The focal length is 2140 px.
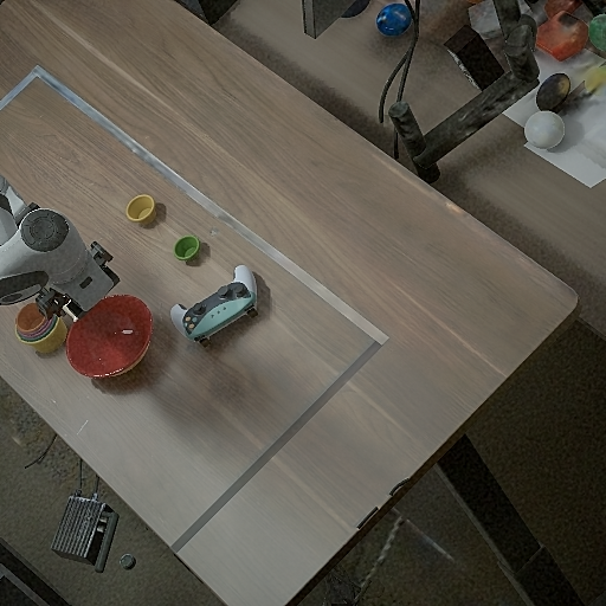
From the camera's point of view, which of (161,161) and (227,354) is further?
(161,161)

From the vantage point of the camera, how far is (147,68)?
401.2 centimetres

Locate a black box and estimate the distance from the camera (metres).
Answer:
(485, 65), 3.868 metres

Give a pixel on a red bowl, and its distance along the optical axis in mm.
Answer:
[117, 329], 3698 mm

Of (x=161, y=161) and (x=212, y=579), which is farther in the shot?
(x=161, y=161)

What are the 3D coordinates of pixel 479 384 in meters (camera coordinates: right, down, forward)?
(0.279, 0.128, 3.366)

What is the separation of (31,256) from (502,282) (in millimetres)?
773

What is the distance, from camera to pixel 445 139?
3.754 metres

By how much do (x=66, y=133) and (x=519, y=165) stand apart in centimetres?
85.7

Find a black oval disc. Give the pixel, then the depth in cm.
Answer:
(546, 96), 382.9 cm

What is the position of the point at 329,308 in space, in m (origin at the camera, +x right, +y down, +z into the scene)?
(0.044, 0.009, 3.556)

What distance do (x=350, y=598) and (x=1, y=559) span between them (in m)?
0.705

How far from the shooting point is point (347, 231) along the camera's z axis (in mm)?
3627

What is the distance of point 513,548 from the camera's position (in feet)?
12.028

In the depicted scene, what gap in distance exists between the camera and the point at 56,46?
413.6cm

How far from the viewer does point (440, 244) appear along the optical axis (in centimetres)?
353.8

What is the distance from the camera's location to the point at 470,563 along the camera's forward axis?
4.235m

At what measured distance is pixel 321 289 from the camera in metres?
3.583

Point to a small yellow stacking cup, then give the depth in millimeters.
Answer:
[141,211], 3823 millimeters

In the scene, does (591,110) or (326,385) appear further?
(591,110)

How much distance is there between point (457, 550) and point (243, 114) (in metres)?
1.017
